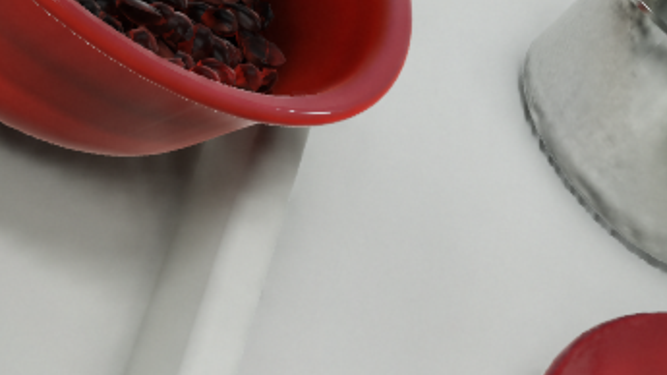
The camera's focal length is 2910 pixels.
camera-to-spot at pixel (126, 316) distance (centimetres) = 62.7
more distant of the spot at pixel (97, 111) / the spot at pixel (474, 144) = spot at pixel (474, 144)
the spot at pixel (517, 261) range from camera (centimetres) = 76.7
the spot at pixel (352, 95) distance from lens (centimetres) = 63.0
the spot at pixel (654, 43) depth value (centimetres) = 79.1
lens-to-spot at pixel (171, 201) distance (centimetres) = 66.5
